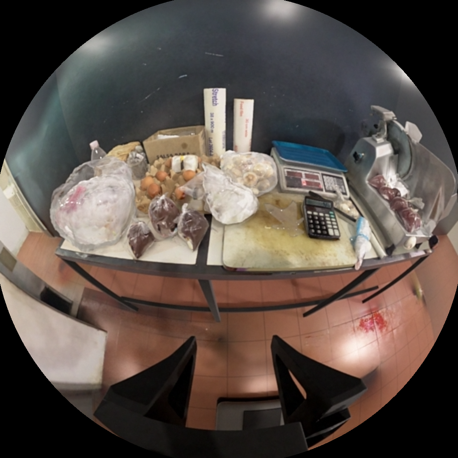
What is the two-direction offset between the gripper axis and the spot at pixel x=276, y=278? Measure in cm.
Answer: 11.7 centimeters to the right / 8.2 centimeters down
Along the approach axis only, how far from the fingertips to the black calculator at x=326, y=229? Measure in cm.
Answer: about 32.4 centimeters
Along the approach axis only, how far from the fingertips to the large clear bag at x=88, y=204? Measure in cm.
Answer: about 20.5 centimeters
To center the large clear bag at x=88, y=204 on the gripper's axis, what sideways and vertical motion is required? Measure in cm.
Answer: 34.3 centimeters to the left / 11.5 centimeters up
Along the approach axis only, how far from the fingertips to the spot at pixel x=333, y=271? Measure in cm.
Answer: about 26.6 centimeters
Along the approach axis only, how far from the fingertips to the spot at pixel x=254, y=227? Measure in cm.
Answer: about 35.3 centimeters
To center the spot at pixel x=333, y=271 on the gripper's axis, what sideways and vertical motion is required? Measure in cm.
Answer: 28.5 centimeters to the right / 7.1 centimeters down
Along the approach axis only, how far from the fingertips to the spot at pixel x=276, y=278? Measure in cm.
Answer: about 27.8 centimeters
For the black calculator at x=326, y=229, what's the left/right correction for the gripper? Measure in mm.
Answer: 281 millimeters to the right
